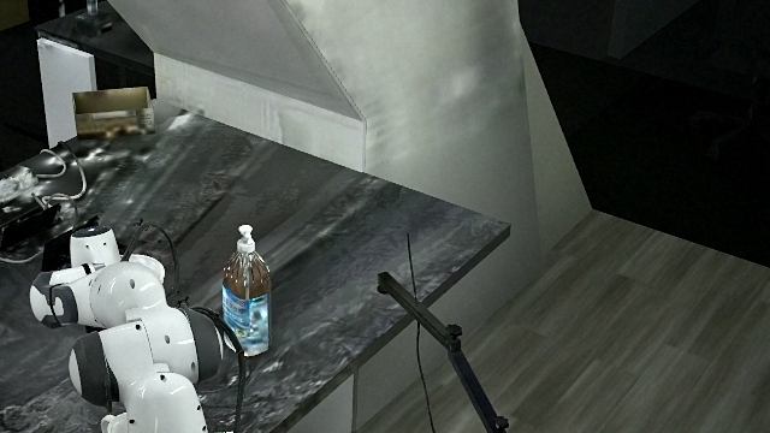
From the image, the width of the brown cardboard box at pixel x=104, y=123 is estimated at 0.23 meters.
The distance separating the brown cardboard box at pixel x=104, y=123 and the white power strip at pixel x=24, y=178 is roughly 0.37 meters.
